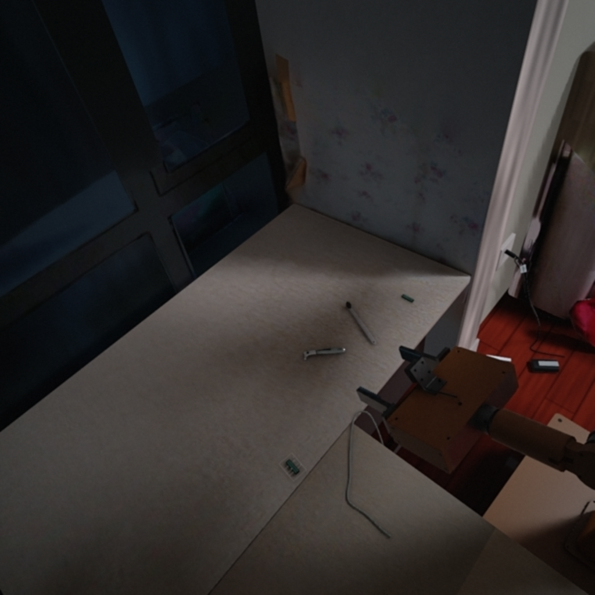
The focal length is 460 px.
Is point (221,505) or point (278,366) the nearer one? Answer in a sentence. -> When point (221,505) and point (278,366) are compared by distance to the camera, the closer is point (221,505).
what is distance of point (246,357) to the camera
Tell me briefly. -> The picture puts point (246,357) at a depth of 1.34 metres.
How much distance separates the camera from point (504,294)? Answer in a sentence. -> From where the picture was taken, point (504,294) is about 2.16 metres away.
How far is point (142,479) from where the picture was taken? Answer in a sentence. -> The distance between the camera and point (142,479) comes out to 1.14 metres.
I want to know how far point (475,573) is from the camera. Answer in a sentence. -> Relative to the camera, point (475,573) sits at a depth of 0.92 metres.
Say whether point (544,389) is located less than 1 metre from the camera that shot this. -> no
